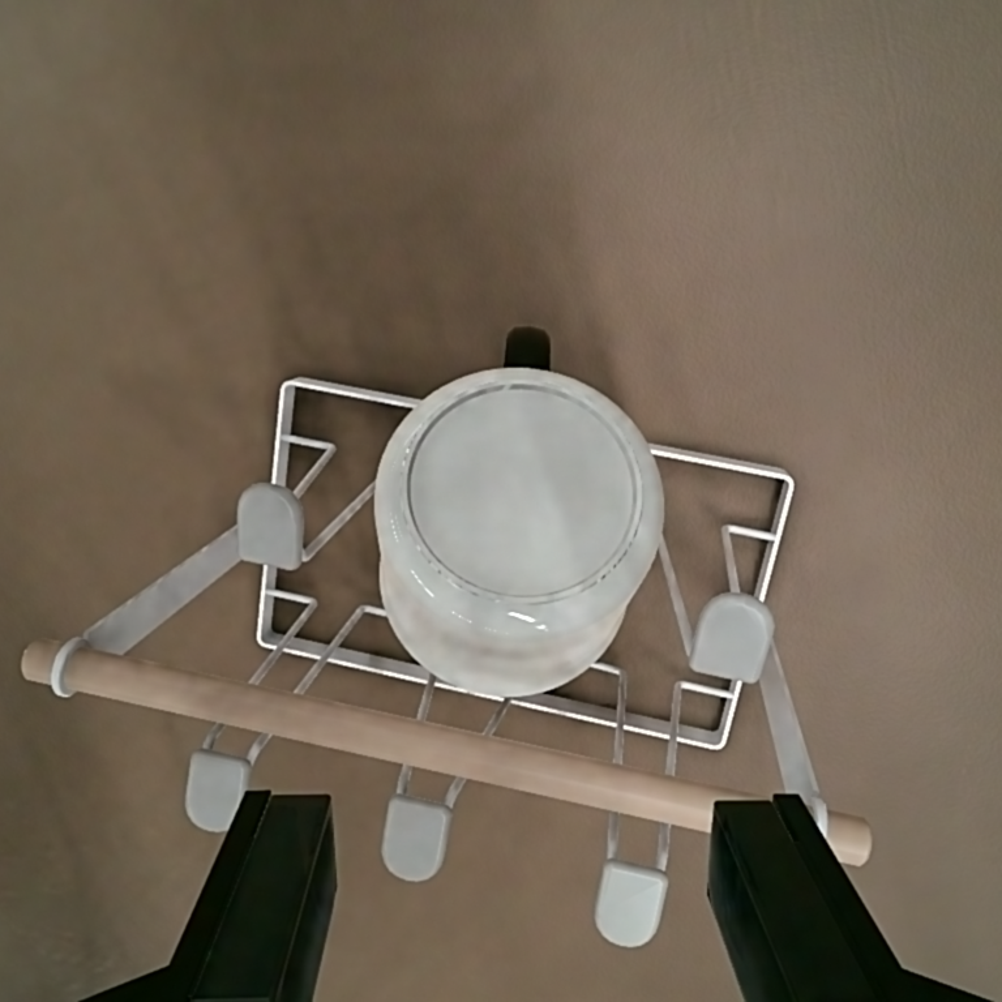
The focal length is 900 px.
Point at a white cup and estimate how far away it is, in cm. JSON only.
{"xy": [492, 587], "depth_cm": 24.7}
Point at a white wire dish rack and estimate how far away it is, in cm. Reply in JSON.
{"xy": [624, 894], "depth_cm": 27.3}
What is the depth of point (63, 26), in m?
0.39
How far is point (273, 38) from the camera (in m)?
0.38
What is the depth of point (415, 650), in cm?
31.6
